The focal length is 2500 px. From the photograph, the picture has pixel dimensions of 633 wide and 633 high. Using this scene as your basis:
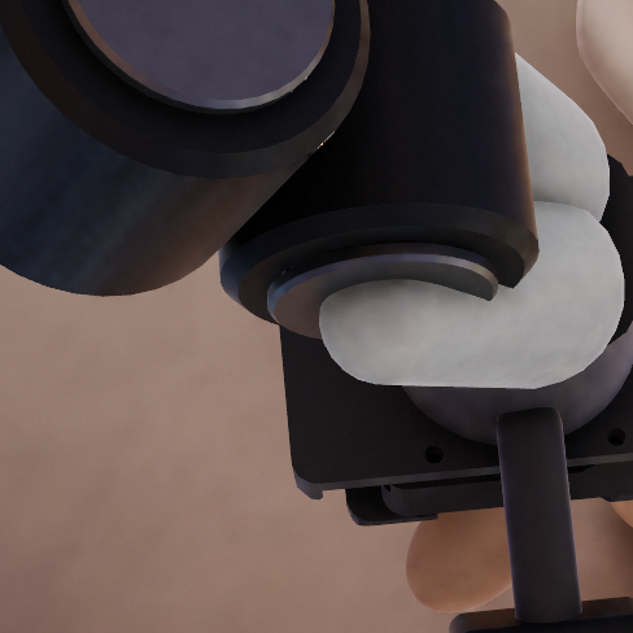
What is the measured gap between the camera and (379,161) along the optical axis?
1.406 feet

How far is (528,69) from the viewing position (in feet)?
1.604

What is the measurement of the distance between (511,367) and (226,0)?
4.37 inches

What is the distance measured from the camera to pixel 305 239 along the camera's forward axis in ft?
1.412

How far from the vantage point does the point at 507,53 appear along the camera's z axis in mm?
455

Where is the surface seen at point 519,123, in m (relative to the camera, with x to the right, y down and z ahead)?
(0.037, -0.035, 0.451)

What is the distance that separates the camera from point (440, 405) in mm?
531

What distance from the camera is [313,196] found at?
42.9 centimetres

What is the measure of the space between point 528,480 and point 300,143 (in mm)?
145

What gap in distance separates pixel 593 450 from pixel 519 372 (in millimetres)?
71

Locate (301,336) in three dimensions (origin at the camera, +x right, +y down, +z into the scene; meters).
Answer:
(-0.003, 0.004, 0.552)

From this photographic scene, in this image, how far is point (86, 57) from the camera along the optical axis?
38.1cm

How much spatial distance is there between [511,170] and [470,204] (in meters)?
0.015

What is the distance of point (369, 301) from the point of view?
438 millimetres

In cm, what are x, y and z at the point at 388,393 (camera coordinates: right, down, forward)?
(1.6, 1.7, 54.7)

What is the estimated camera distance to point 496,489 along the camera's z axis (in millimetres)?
559

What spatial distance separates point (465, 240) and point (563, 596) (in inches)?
4.19
